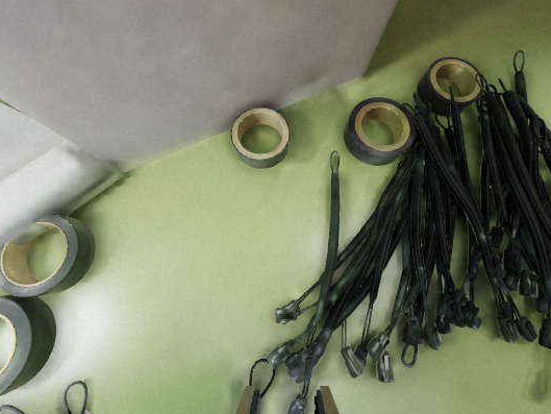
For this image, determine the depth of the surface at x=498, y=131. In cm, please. 19 cm
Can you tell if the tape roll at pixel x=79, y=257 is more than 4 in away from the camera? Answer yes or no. yes
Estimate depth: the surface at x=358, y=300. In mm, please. 171 mm
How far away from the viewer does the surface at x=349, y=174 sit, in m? 0.20 m
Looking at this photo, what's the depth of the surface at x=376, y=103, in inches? 8 in
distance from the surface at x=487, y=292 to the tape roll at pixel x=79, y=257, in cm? 29 cm
